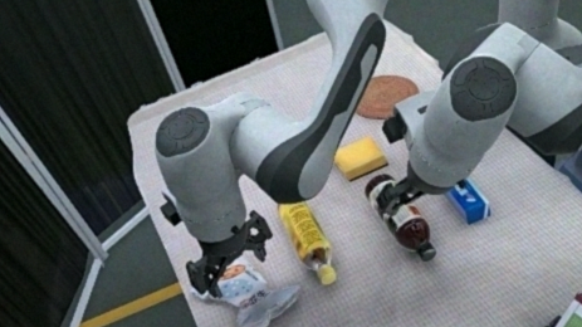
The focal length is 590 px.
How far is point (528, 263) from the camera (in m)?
0.975
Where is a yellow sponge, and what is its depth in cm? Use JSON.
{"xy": [366, 152], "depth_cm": 117.5}
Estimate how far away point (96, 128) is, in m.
1.925
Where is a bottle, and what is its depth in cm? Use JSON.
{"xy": [318, 255], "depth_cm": 99.9}
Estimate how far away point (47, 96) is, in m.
1.757
